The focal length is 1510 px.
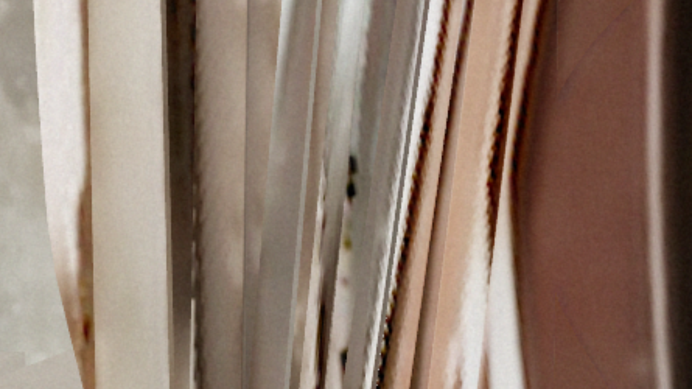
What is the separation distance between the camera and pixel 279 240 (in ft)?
1.262

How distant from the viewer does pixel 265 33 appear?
43.0 centimetres

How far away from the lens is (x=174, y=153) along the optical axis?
434mm

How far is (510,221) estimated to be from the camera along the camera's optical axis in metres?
0.420

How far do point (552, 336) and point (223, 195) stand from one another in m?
0.099

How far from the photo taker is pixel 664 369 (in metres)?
0.414

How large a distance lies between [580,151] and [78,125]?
0.474 ft

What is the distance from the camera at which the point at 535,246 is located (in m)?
0.419

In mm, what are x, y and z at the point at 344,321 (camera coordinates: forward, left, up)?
(427, 0, -36)

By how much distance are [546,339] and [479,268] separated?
29 millimetres

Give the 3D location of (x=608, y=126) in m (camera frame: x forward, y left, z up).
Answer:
(0.417, -0.073, 0.019)

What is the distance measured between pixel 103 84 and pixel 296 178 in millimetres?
66

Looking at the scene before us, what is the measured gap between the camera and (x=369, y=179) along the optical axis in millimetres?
425

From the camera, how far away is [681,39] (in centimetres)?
41.6
